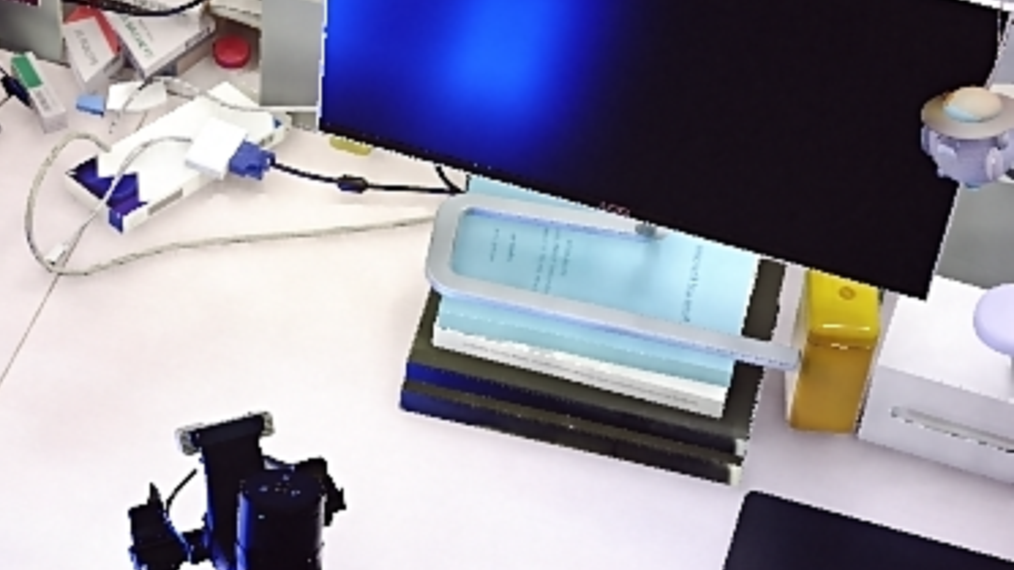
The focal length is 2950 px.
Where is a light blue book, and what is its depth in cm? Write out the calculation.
Location: (617, 268)
Opposite edges: (460, 230), (746, 292)
Span in the image = sqrt((746 - 460)^2 + (292 - 230)^2) = 293 px
True span ≈ 24.5 cm
Distance from the camera = focal length * true span / span in the image = 2950 * 24.5 / 293 = 246.7 cm
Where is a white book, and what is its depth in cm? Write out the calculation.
Location: (631, 385)
Opposite edges: (433, 330), (724, 403)
Span in the image = sqrt((724 - 433)^2 + (403 - 330)^2) = 300 px
True span ≈ 24.8 cm
Distance from the camera = focal length * true span / span in the image = 2950 * 24.8 / 300 = 243.9 cm
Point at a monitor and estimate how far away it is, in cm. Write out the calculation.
Location: (546, 77)
Opposite edges: (322, 45), (953, 207)
Span in the image = sqrt((953 - 322)^2 + (207 - 45)^2) = 651 px
True span ≈ 51.6 cm
Distance from the camera = focal length * true span / span in the image = 2950 * 51.6 / 651 = 233.8 cm
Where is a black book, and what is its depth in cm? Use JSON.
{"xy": [560, 388], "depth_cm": 244.7}
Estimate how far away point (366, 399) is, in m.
2.493
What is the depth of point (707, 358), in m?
2.412
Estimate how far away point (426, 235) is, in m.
2.617
